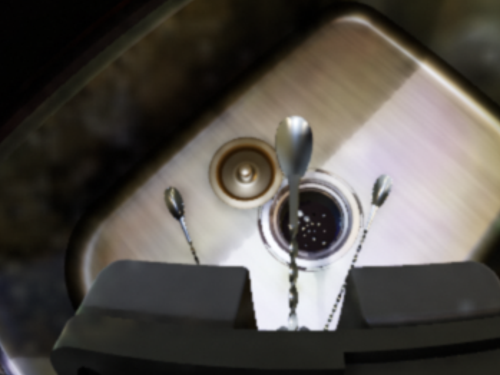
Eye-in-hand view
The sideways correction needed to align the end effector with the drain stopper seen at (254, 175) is 4.2 centimetres left.
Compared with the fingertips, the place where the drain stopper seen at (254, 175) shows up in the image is higher.
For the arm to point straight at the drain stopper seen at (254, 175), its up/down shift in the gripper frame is 8.3 centimetres down.
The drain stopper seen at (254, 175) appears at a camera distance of 45.1 centimetres.
